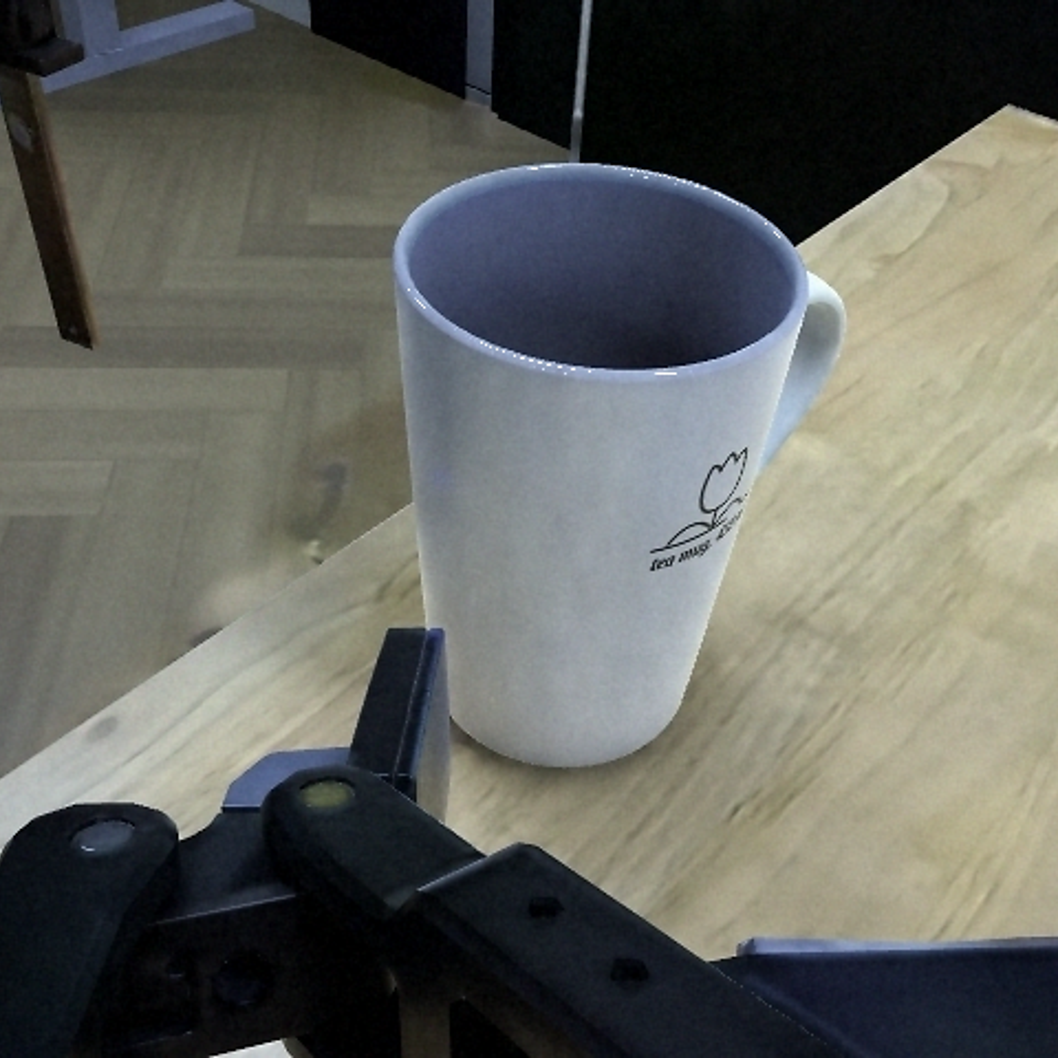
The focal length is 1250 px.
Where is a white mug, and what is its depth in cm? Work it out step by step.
Position in the image: (633, 349)
Endpoints: (608, 165), (656, 735)
Span in the image = √((656 - 608)² + (735 - 165)²) = 572 px
Physical span ≈ 13.8 cm
Distance = focal length × physical span / span in the image = 1250 × 13.8 / 572 = 30.2 cm
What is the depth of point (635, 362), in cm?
31.1
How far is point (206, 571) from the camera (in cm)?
130.5
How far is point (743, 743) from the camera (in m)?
0.325
